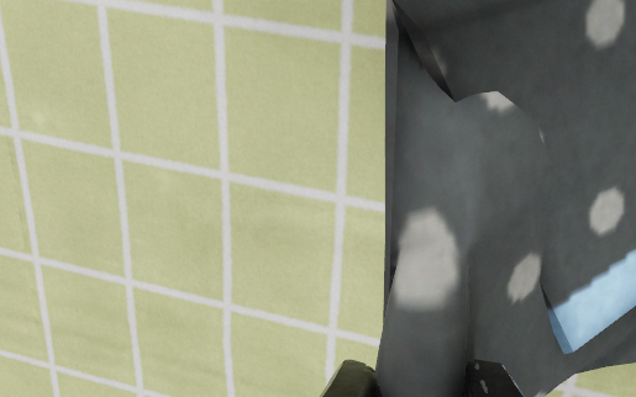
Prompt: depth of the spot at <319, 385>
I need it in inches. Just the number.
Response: 10.3

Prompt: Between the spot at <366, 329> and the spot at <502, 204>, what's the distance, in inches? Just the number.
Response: 5.2

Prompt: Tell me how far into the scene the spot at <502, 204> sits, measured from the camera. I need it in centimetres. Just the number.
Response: 12.1

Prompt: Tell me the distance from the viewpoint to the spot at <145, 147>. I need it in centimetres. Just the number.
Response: 25.7

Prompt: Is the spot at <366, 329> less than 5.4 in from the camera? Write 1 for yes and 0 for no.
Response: 0

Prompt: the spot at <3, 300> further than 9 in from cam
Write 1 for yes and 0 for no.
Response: 1

